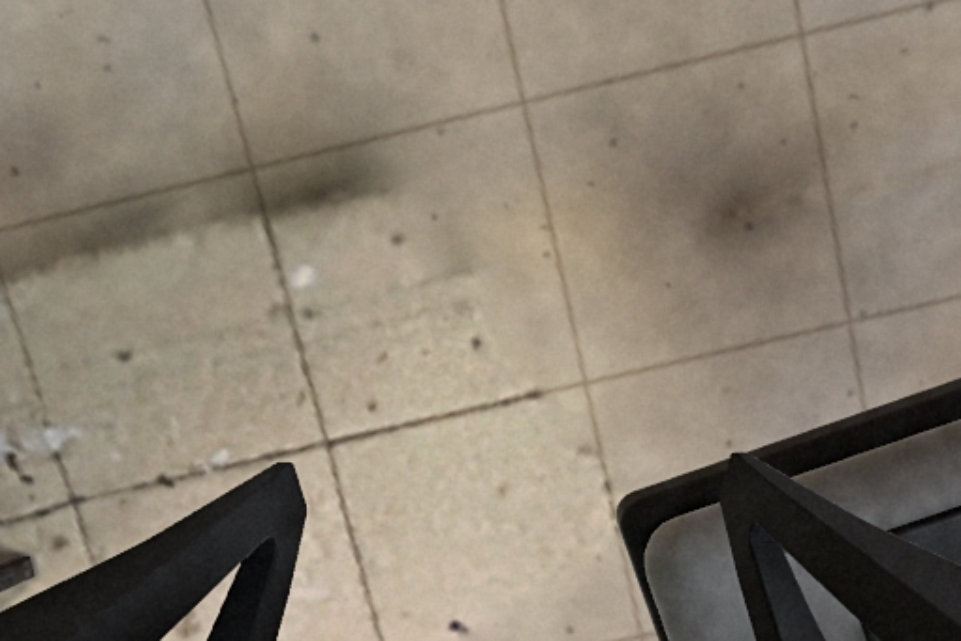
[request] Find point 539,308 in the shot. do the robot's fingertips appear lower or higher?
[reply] lower
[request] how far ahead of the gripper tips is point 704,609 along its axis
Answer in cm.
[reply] about 15.7cm
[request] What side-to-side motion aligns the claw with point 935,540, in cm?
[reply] right by 29.8cm
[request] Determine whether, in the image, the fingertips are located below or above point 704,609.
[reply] above
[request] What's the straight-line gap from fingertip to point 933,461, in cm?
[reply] about 42.7cm
